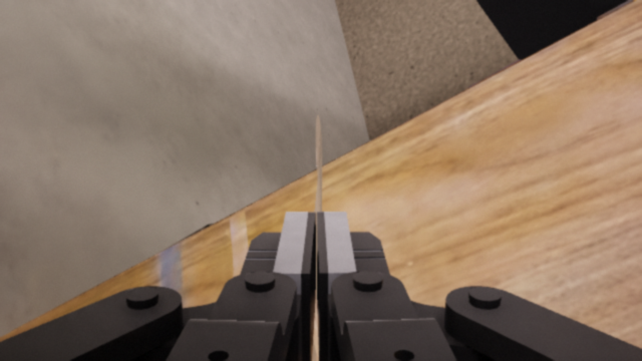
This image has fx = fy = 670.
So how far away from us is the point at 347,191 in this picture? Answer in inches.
Roughly 14.8 inches from the viewpoint.
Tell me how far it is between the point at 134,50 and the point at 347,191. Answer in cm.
Somewhere around 63.8 centimeters.
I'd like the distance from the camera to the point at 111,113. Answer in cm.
Roughly 82.1 centimeters.
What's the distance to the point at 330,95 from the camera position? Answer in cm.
Somewhere near 145.4 centimeters.
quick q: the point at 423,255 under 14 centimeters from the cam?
No
